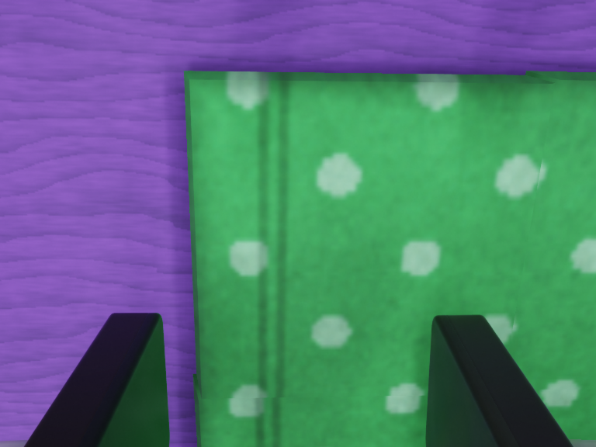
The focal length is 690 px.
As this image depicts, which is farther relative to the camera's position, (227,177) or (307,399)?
(307,399)

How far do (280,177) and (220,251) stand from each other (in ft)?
0.067

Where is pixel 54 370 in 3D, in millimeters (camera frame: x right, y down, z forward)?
(-56, 34, 157)

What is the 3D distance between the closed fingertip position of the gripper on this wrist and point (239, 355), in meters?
0.054

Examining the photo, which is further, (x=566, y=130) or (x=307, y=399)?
(x=307, y=399)

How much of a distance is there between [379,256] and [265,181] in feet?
0.095

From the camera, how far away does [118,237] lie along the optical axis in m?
0.144

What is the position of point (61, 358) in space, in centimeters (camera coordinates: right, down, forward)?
(-5.4, 3.1, 15.5)

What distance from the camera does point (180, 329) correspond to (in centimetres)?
15.4

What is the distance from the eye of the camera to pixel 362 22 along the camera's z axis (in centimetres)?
13.0

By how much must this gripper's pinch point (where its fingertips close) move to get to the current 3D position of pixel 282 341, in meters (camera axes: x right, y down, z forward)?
(-0.004, 0.004, 0.051)

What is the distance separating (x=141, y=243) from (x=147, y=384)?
0.064 meters

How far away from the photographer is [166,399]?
0.321ft

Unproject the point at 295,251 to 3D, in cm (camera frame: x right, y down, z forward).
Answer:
(-0.1, 0.6, 14.3)

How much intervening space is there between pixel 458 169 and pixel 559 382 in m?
0.059

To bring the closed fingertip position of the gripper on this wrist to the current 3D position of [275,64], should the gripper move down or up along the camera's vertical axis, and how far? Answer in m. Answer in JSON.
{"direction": "up", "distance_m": 0.052}

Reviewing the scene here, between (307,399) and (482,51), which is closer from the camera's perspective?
(482,51)

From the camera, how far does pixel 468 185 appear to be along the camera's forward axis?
139 millimetres

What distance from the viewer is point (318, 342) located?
15.2 cm

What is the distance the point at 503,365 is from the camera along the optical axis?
7.9 cm

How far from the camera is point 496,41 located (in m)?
0.132

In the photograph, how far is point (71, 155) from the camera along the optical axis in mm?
137

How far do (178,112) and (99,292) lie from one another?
44 millimetres

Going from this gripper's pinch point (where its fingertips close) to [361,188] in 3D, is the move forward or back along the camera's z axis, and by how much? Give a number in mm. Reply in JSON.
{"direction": "forward", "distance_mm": 38}
